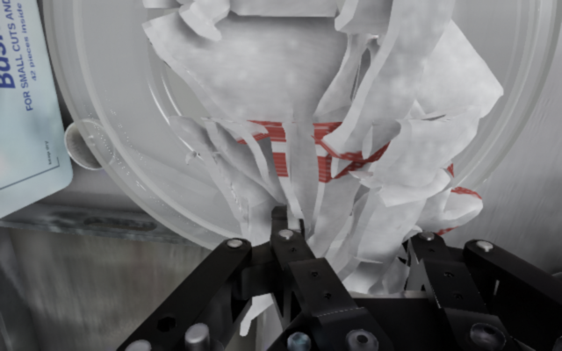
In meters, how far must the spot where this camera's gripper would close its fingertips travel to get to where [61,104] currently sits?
0.25

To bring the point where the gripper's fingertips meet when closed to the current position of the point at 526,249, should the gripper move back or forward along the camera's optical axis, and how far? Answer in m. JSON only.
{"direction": "forward", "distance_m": 0.125}

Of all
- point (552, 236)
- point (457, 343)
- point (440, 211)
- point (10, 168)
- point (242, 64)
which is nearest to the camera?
point (457, 343)

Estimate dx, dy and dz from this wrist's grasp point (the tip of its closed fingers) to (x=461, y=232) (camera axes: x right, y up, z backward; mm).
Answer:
(132, -31, -124)

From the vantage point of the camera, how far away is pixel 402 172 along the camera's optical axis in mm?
92

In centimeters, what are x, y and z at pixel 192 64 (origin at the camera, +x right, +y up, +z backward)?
(-3.3, 4.2, -12.7)

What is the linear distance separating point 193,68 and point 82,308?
345mm

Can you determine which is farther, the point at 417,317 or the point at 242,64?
the point at 242,64

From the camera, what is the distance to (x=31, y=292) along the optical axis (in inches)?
13.98

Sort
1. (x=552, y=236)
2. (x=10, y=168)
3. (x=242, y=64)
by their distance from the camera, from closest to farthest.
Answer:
(x=242, y=64) < (x=10, y=168) < (x=552, y=236)

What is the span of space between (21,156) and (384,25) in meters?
0.27

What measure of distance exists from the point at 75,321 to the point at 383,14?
0.43 metres

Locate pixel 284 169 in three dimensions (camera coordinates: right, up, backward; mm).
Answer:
(2, 2, -131)

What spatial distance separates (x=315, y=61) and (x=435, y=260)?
8.6 centimetres

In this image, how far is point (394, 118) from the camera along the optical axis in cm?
8.9

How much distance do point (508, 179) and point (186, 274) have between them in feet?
0.98

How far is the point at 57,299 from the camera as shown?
0.36 metres

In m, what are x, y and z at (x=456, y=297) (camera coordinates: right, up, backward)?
(0.046, -0.032, -0.088)

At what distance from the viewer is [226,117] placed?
125 mm

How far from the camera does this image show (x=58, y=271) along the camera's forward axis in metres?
0.34

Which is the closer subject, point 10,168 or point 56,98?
point 10,168

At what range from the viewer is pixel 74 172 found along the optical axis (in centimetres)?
30.3

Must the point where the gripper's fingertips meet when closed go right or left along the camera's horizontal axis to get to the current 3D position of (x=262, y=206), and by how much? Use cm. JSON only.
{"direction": "left", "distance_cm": 3.5}

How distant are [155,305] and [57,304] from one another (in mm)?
110

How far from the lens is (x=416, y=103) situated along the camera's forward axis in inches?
4.90

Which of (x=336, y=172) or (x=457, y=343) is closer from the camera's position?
(x=457, y=343)

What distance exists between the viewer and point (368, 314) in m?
0.08
